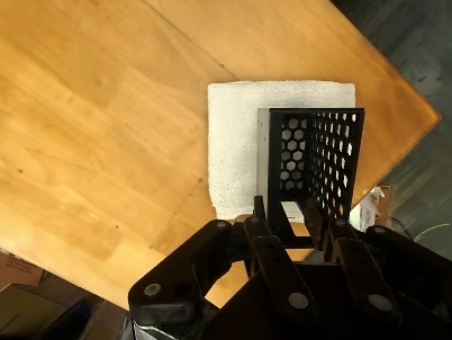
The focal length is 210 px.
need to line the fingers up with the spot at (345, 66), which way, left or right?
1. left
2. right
2
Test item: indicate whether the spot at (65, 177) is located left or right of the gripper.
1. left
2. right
1
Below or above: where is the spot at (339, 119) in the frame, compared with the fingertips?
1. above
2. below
1
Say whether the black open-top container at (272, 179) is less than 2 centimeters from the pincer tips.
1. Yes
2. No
2
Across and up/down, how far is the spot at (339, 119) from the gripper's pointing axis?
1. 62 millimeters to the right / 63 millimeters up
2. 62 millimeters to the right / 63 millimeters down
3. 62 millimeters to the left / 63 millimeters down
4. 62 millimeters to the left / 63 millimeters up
1
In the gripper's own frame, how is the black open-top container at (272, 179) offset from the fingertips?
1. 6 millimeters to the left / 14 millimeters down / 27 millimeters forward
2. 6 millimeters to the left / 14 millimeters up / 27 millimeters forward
2
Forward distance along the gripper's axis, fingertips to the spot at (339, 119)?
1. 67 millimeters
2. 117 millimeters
1
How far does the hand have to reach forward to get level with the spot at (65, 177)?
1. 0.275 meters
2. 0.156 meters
2
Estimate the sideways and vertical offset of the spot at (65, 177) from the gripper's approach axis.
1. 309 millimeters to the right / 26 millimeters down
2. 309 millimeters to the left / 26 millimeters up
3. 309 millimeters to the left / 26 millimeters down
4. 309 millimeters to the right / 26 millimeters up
3
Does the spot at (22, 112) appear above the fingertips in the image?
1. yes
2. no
1
